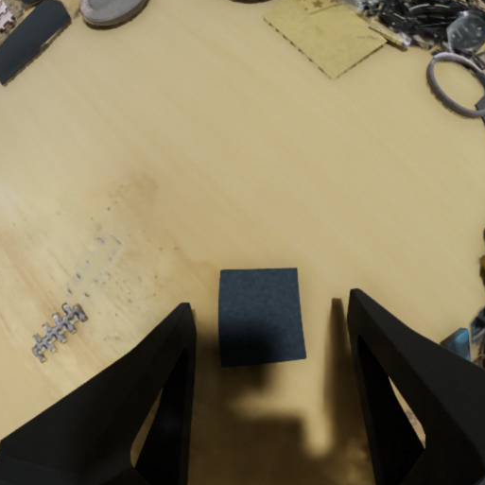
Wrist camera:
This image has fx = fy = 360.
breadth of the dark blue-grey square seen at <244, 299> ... 2.9 cm
